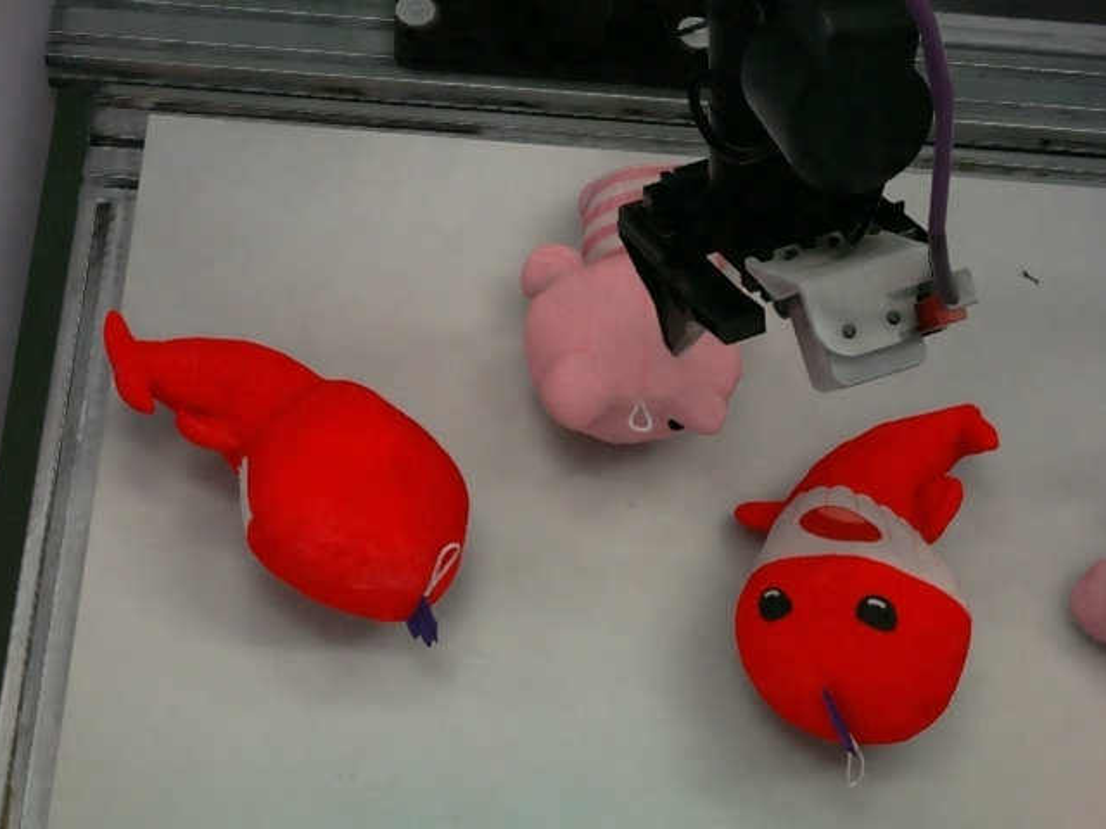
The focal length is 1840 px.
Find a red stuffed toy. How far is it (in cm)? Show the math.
Pixel: (870, 612)
Edge pixels: (752, 573), (967, 603)
Apparent span = sqrt((967 - 752)**2 + (603 - 573)**2) = 217 px
Actual span ~ 10.4 cm
Distance = focal length * actual span / apparent span = 1840 * 10.4 / 217 = 88.2 cm
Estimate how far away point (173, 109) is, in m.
1.129
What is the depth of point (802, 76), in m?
0.668
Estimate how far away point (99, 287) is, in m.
1.051
